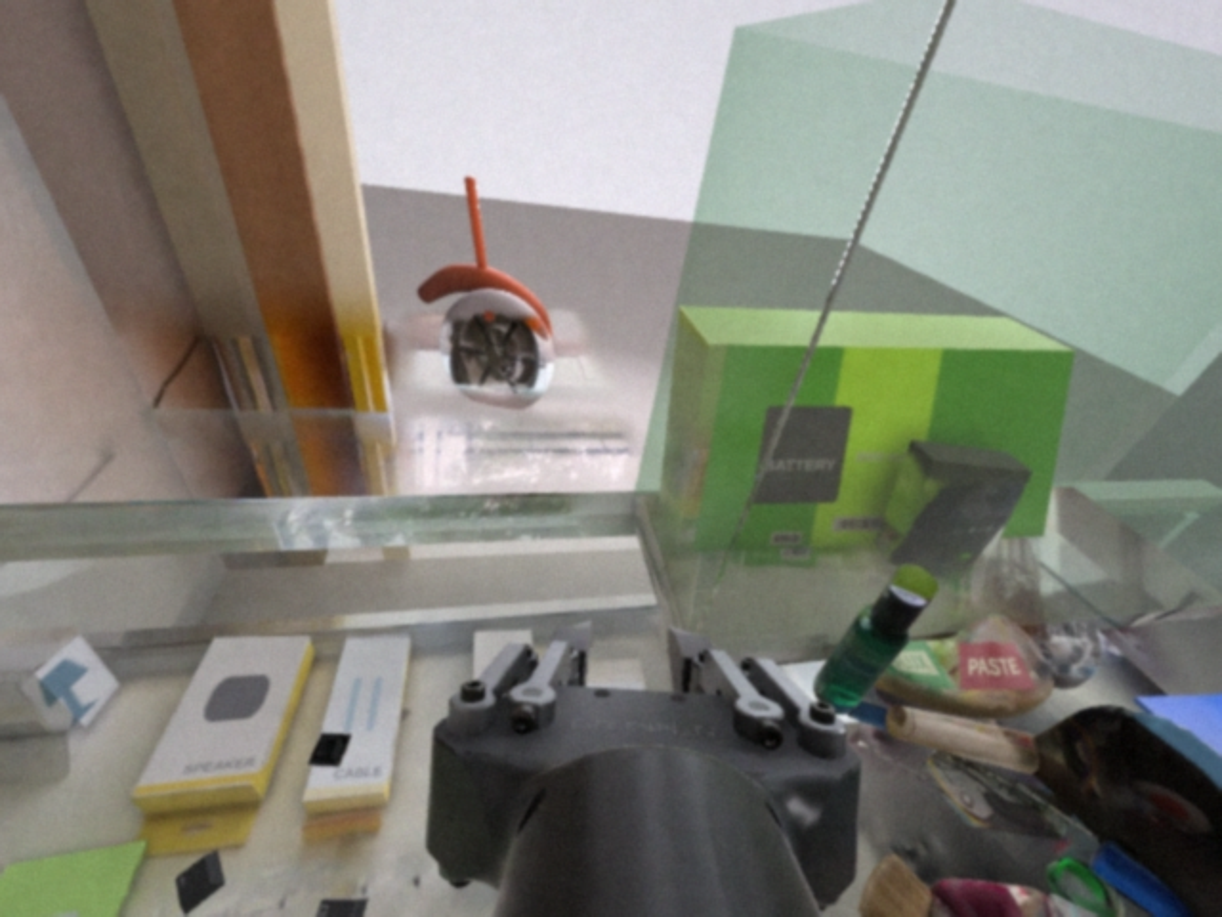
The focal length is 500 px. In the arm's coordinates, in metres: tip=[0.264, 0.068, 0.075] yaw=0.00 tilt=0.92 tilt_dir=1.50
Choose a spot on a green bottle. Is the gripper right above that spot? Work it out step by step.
Green bottle: at (841, 677)
Where the gripper would land: (590, 770)
Offset right in the picture ≈ 0.166 m
Offset up in the picture ≈ 0.060 m
Picture right, in the arm's axes = (cos(yaw), sin(yaw)) = (cos(0.00), sin(0.00)) = (1.000, 0.000)
Picture up, in the arm's axes = (-sin(yaw), cos(yaw)) = (0.000, 1.000)
Move = offset right × picture right + offset up × picture up = 0.166 × (1.000, 0.000) + 0.060 × (0.000, 1.000) = (0.166, 0.060) m
Target = tip + move = (0.264, 0.068) + (0.166, 0.060) = (0.430, 0.128) m
Length of the move = √(0.166² + 0.060²) = 0.177 m
Lined up (within 0.02 m)? 0.177 ≥ 0.02, so no
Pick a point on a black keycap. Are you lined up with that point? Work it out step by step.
Black keycap: at (207, 875)
Where the gripper would land: (590, 770)
Offset right in the picture ≈ -0.183 m
Offset up in the picture ≈ -0.070 m
Picture right, in the arm's axes = (cos(yaw), sin(yaw)) = (cos(0.00), sin(0.00)) = (1.000, 0.000)
Picture up, in the arm's axes = (-sin(yaw), cos(yaw)) = (0.000, 1.000)
Move = offset right × picture right + offset up × picture up = -0.183 × (1.000, 0.000) + (-0.070) × (0.000, 1.000) = (-0.183, -0.070) m
Target = tip + move = (0.264, 0.068) + (-0.183, -0.070) = (0.081, -0.002) m
Length of the move = √((-0.183)² + (-0.070)²) = 0.196 m
Lined up (within 0.02 m)? 0.196 ≥ 0.02, so no
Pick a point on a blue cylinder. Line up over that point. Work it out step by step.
Blue cylinder: at (1123, 866)
Where the gripper would land: (590, 770)
Offset right in the picture ≈ 0.307 m
Offset up in the picture ≈ -0.030 m
Picture right, in the arm's axes = (cos(yaw), sin(yaw)) = (cos(0.00), sin(0.00)) = (1.000, 0.000)
Picture up, in the arm's axes = (-sin(yaw), cos(yaw)) = (0.000, 1.000)
Move = offset right × picture right + offset up × picture up = 0.307 × (1.000, 0.000) + (-0.030) × (0.000, 1.000) = (0.307, -0.030) m
Target = tip + move = (0.264, 0.068) + (0.307, -0.030) = (0.571, 0.038) m
Length of the move = √(0.307² + (-0.030)²) = 0.308 m
Lined up already (within 0.02 m)? 0.308 ≥ 0.02, so no
